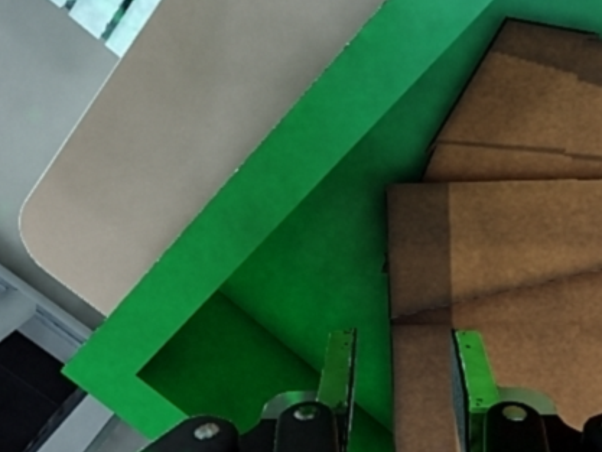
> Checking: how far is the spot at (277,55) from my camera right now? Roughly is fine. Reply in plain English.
The camera sees the spot at (277,55) at a depth of 10 inches.
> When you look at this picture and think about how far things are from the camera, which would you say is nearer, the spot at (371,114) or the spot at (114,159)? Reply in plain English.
Of the spot at (371,114) and the spot at (114,159), the lower depth value goes to the spot at (371,114).
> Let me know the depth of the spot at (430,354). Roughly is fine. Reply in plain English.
The spot at (430,354) lies at roughly 10 inches from the camera.
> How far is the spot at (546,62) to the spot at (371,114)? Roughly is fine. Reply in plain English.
distance from the spot at (546,62) to the spot at (371,114) is roughly 4 inches
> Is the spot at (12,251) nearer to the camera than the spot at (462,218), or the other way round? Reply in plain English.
Between the spot at (12,251) and the spot at (462,218), the nearer to the camera turns out to be the spot at (462,218).
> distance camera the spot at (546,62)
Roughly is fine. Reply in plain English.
The distance from the camera to the spot at (546,62) is 8 inches.
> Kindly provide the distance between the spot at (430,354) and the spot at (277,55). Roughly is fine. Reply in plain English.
The distance separating the spot at (430,354) and the spot at (277,55) is roughly 6 inches.
